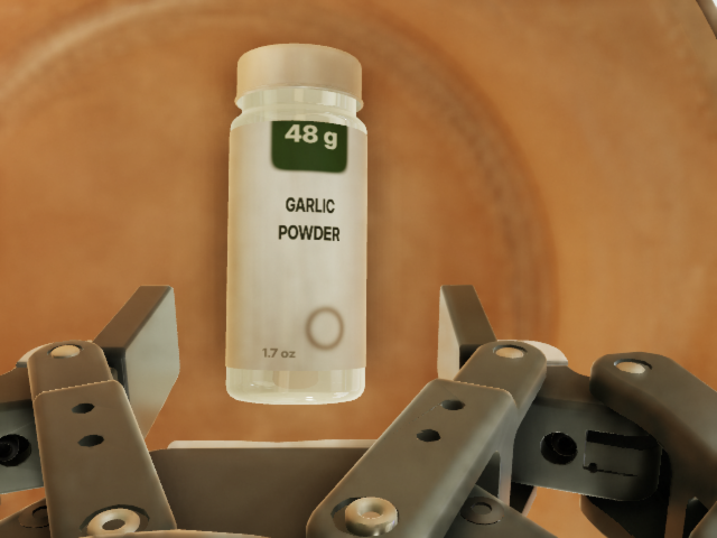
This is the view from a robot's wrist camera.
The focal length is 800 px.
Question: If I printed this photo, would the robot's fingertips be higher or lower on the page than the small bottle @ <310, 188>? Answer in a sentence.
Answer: The robot's fingertips are lower in the photo.

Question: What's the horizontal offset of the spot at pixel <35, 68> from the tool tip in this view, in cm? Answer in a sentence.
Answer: It's 9.6 cm to the left.

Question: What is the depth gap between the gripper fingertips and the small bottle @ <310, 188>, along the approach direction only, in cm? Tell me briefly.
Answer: Estimated 5.8 cm.

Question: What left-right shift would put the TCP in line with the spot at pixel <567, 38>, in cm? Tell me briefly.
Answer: Roughly 6.2 cm to the right.

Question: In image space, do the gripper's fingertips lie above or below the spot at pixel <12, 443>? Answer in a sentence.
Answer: In the picture, the gripper's fingertips are above the spot at pixel <12, 443>.

